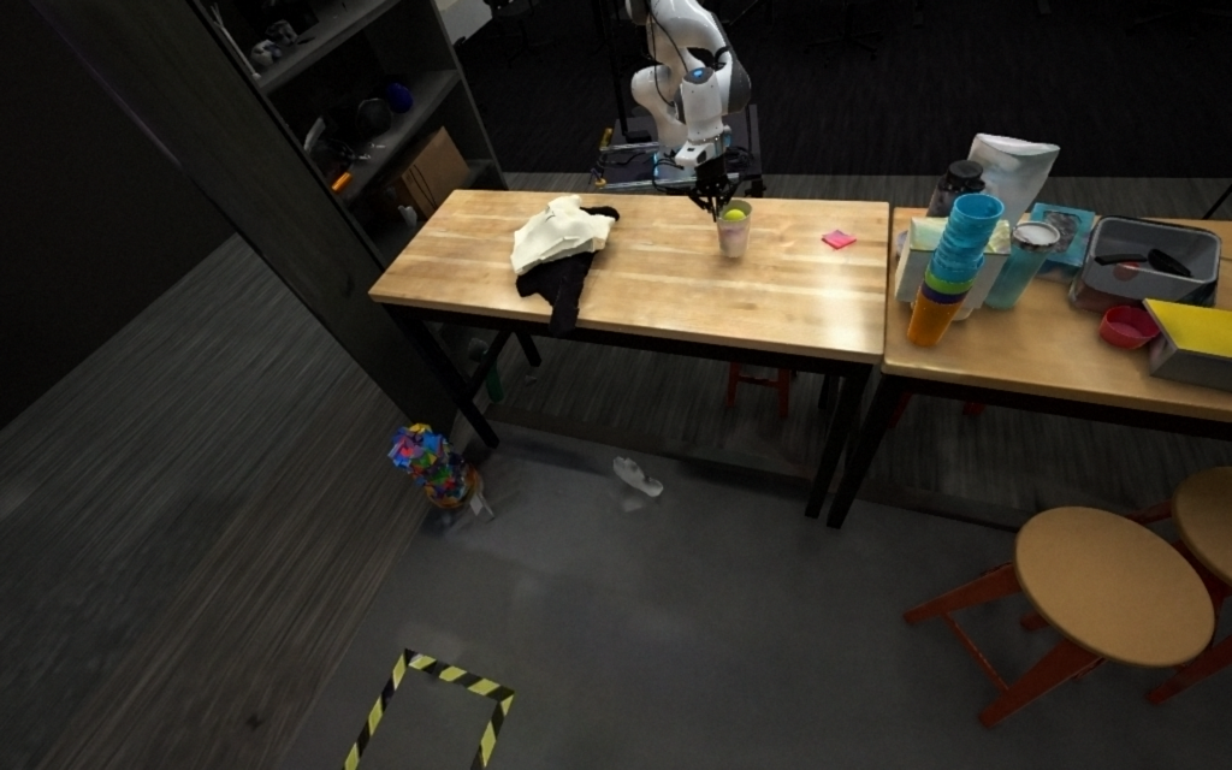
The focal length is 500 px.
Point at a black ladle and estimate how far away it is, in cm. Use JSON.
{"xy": [1164, 266], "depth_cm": 106.5}
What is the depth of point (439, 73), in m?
2.281
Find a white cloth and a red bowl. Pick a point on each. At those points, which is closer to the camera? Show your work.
White cloth: at (555, 232), depth ≈ 147.0 cm
Red bowl: at (1130, 331), depth ≈ 107.3 cm
Depths: 107.3 < 147.0
Closer to the camera: red bowl
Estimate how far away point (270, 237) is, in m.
1.523
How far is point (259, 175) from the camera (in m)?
1.501
